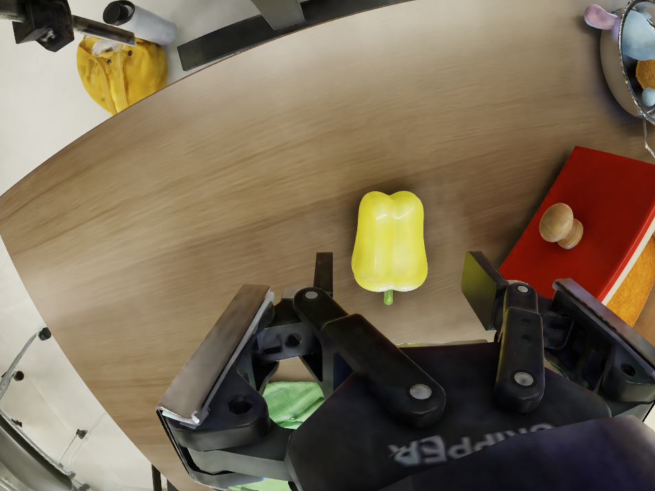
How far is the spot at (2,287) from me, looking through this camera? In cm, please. 110.4cm, roughly.
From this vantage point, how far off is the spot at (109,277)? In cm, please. Depth: 25.2cm.
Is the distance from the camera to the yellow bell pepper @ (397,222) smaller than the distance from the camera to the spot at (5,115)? Yes
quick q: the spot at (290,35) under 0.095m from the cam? No
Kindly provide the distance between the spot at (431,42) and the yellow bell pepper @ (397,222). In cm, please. roughly 11.5cm
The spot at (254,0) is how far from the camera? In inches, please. Roughly 19.6in.
